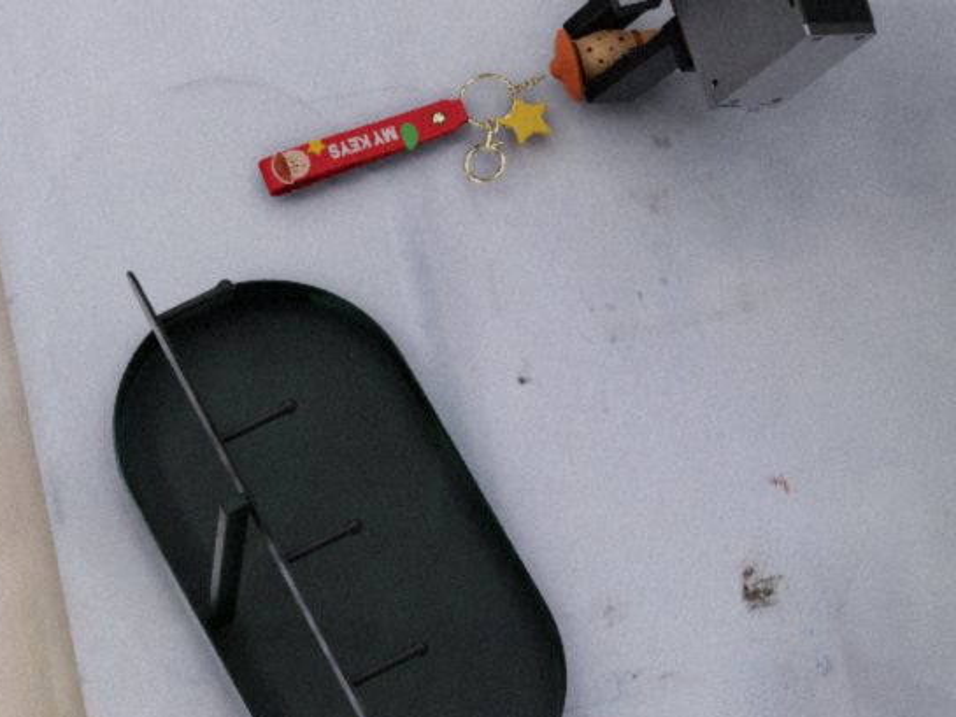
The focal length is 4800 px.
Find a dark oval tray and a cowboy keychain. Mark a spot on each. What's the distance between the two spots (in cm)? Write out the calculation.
Dark oval tray: pixel (304, 391), depth: about 239.2 cm
Cowboy keychain: pixel (355, 153), depth: about 241.3 cm
Gap in the image plane: about 12.3 cm
Depth gap = 241.3 - 239.2 = 2.1 cm
Straight-line distance = sqrt(gap in the image plane^2 + depth gap^2) = sqrt(12.3^2 + 2.1^2) = 12.5 cm
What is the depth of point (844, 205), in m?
2.42
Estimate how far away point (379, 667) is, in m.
2.16
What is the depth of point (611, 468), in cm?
237.8
